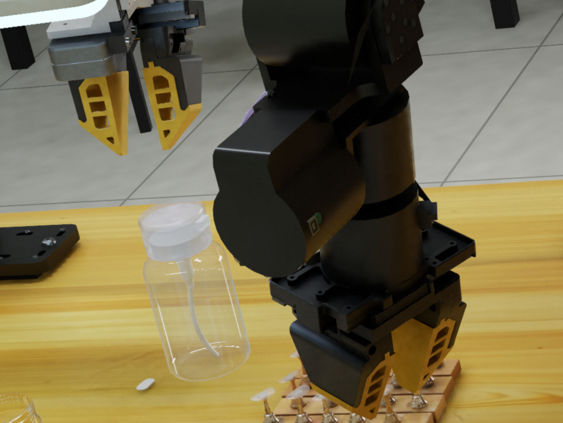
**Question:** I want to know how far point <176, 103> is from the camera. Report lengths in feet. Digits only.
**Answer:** 4.9

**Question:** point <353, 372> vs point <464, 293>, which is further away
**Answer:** point <464, 293>

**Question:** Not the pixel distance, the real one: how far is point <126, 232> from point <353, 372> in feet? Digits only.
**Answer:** 2.0

